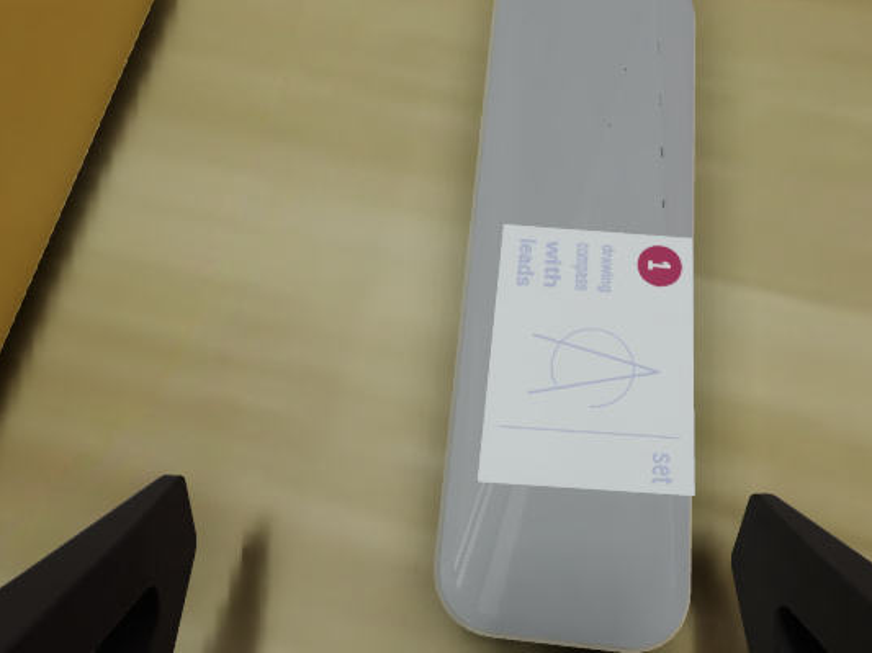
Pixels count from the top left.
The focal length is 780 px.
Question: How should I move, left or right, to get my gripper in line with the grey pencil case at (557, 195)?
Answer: right

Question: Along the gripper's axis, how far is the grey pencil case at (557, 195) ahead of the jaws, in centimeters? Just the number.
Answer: 6

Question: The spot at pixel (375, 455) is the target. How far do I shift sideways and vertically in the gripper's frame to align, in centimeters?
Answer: 2 left and 2 down

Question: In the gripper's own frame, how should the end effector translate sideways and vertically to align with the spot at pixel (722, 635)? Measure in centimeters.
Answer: 5 right and 4 down

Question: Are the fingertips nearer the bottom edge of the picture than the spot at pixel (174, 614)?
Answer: no

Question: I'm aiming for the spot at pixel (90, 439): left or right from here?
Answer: left

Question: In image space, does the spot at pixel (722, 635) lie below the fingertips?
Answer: yes

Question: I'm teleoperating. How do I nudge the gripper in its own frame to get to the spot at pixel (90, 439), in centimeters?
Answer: 7 left, 2 down and 4 forward

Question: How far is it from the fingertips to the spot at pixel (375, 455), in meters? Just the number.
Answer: 0.04

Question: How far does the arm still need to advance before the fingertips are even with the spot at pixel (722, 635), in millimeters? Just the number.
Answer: 11

